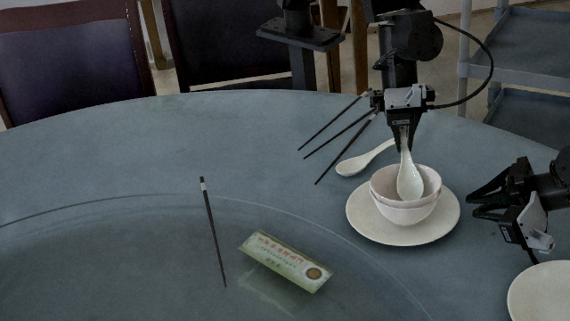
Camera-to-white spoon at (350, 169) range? Around 118.1 cm.
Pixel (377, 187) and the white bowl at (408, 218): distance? 7.8 cm or so.
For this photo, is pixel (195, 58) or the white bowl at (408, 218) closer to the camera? The nearer one is the white bowl at (408, 218).
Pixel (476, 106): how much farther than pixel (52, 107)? Around 93.3 cm, I think.
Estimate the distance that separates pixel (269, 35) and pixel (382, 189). Best guess: 63.2 cm.
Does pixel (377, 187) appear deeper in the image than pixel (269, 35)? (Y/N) N
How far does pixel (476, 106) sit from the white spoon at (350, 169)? Around 173.8 cm, point to point.
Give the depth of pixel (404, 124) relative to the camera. Maybe 96.4 cm.
